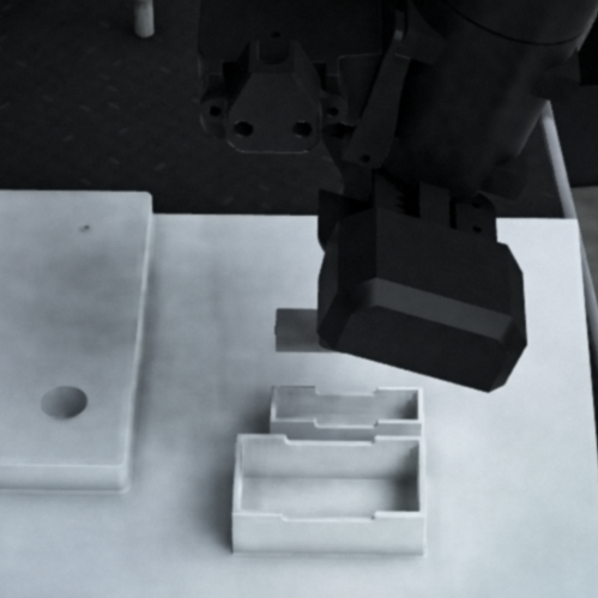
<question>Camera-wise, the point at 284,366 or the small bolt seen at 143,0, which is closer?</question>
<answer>the point at 284,366</answer>
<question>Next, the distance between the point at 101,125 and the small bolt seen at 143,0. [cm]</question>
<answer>6.4 cm</answer>
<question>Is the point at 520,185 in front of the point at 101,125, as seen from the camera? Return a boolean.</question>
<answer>true</answer>
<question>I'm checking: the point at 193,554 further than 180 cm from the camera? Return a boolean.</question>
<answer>false</answer>
